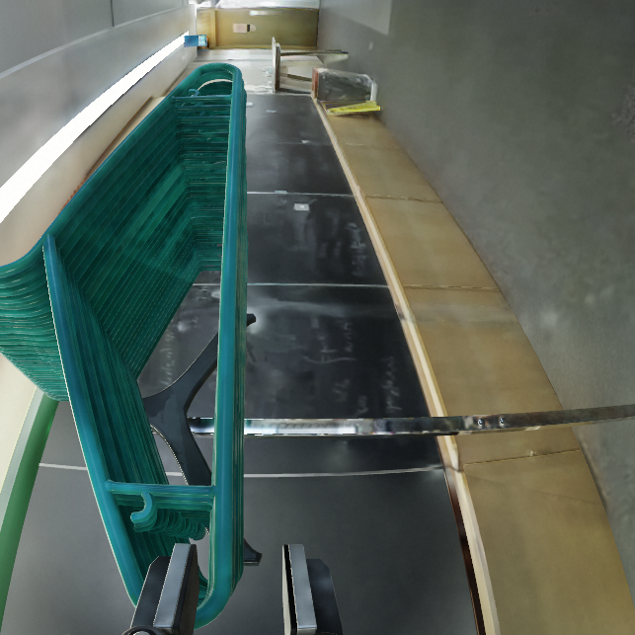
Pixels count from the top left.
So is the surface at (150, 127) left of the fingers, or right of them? Pretty sure it's left.
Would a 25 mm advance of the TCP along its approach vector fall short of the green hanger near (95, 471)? Yes
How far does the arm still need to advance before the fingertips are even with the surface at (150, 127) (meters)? It's 0.230 m.
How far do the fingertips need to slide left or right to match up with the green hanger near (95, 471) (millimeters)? About 68 mm to the left, I think.
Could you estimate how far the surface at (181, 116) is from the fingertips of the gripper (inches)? The fingertips are 13.3 in from the surface at (181, 116).
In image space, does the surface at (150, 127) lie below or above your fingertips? In the photo, the surface at (150, 127) is above the fingertips.
